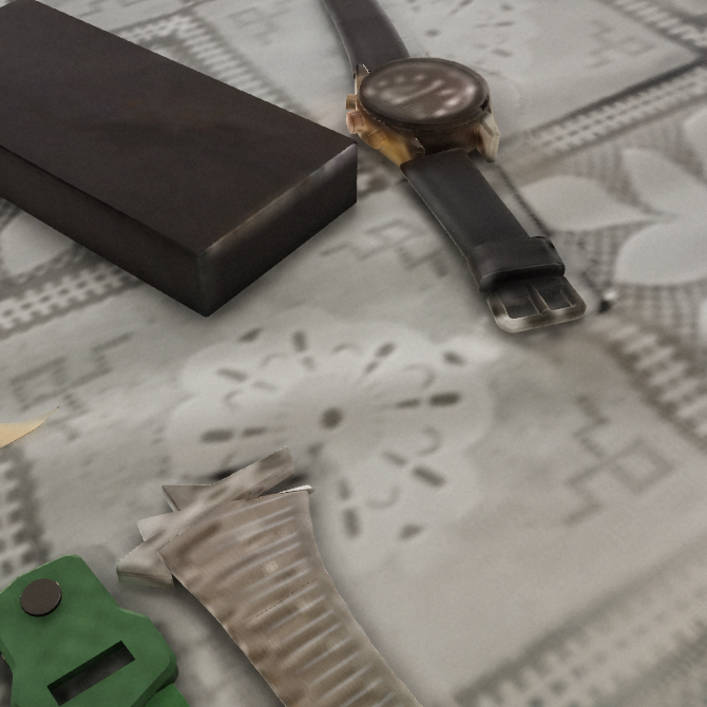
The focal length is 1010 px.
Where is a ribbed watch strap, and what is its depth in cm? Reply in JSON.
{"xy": [252, 595], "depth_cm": 20.4}
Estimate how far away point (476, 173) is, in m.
0.30
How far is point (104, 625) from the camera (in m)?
0.20
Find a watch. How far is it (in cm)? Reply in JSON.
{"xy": [420, 132], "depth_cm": 31.3}
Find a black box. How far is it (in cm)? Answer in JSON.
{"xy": [179, 146], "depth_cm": 29.0}
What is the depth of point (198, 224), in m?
0.26
